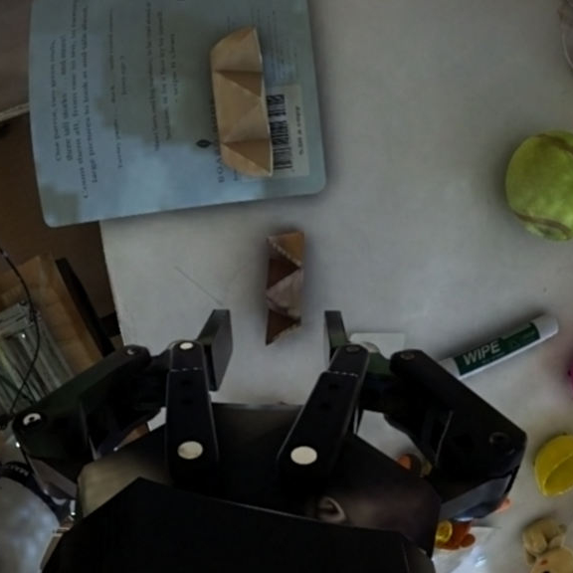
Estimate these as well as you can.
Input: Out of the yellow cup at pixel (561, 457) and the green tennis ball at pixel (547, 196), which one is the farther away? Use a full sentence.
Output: Between the yellow cup at pixel (561, 457) and the green tennis ball at pixel (547, 196), the object deeper in the scene is the yellow cup.
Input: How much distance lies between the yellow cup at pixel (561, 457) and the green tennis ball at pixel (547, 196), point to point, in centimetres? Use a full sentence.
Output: The segment joining the yellow cup at pixel (561, 457) and the green tennis ball at pixel (547, 196) has a length of 23.1 cm.
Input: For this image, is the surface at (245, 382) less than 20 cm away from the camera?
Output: No.
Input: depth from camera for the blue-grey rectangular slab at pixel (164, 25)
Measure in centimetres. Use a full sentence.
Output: Relative to the camera, the blue-grey rectangular slab at pixel (164, 25) sits at a depth of 16.8 cm.
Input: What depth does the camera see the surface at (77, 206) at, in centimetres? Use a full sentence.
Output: The distance from the camera to the surface at (77, 206) is 20.5 cm.
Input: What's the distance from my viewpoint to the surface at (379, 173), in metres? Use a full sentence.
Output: From where the picture was taken, the surface at (379, 173) is about 0.206 m away.
